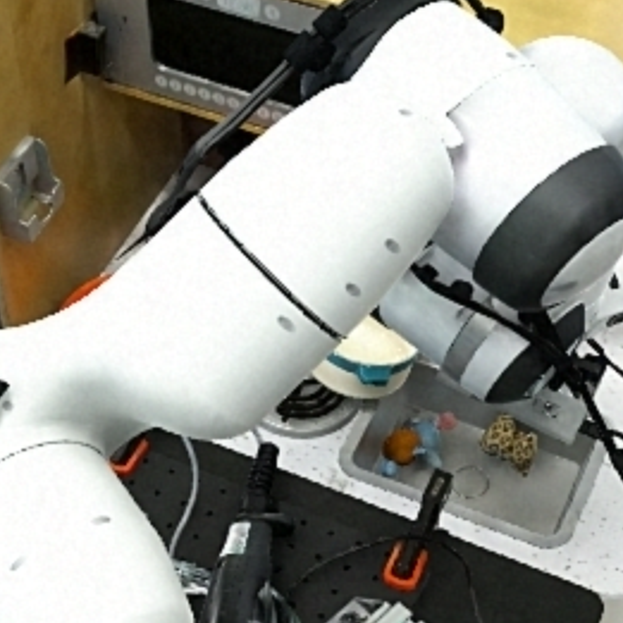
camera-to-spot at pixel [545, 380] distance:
1.2 metres.
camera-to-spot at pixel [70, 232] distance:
1.6 metres.
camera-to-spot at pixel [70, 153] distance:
1.6 metres.
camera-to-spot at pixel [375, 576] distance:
1.2 metres.
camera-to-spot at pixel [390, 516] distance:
1.3 metres.
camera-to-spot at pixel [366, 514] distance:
1.3 metres.
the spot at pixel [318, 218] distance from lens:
0.7 metres.
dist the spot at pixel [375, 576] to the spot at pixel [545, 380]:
0.2 metres.
